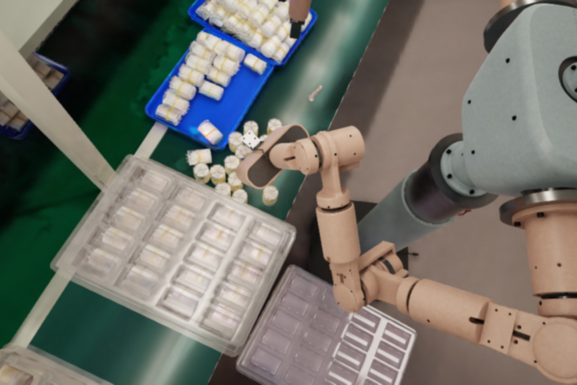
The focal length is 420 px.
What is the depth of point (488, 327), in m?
0.629
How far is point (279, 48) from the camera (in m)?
1.275
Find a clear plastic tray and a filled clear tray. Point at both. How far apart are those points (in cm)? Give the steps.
Clear plastic tray: at (188, 275), depth ≈ 95.3 cm
Filled clear tray: at (258, 210), depth ≈ 107.0 cm
Gap across the image ≈ 19.6 cm
Depth gap = 107.0 − 95.3 = 11.7 cm
Straight-line distance = √(gap across the image² + depth gap²) = √(19.6² + 11.7²) = 22.8 cm
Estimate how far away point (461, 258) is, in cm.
199.7
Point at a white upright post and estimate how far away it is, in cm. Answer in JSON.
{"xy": [6, 63], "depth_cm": 55.4}
